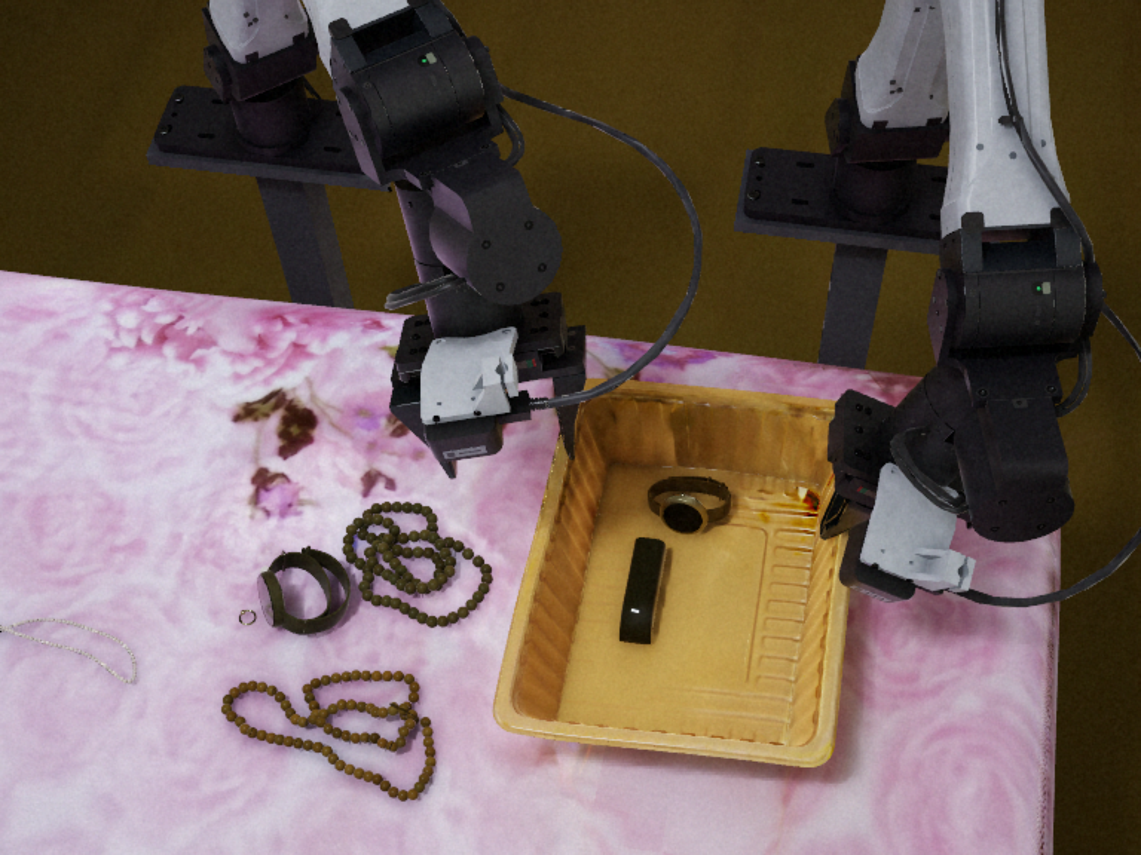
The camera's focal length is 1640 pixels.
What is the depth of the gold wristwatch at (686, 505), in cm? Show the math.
True span ≈ 6.0 cm
Endpoints: (647, 505), (732, 505)
Span in pixels = 732 - 647 = 85 px
Distance from the camera = focal length · true span / span in pixels = 1640 · 6.0 / 85 = 115.8 cm
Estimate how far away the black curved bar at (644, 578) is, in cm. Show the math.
True span ≈ 7.4 cm
Endpoints: (633, 642), (651, 538)
Span in pixels = √((651 - 633)² + (642 - 538)²) = 106 px
Distance from the camera = focal length · true span / span in pixels = 1640 · 7.4 / 106 = 114.5 cm
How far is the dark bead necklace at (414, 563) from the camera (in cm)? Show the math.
True span ≈ 6.8 cm
Endpoints: (374, 605), (440, 537)
Span in pixels = √((440 - 374)² + (605 - 537)²) = 95 px
Distance from the camera = focal length · true span / span in pixels = 1640 · 6.8 / 95 = 117.4 cm
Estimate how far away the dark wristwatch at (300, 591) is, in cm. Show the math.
True span ≈ 6.3 cm
Endpoints: (260, 600), (348, 581)
Span in pixels = √((348 - 260)² + (600 - 581)²) = 90 px
Distance from the camera = focal length · true span / span in pixels = 1640 · 6.3 / 90 = 114.8 cm
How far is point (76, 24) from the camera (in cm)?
232.2
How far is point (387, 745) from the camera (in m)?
1.09
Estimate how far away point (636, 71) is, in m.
2.25
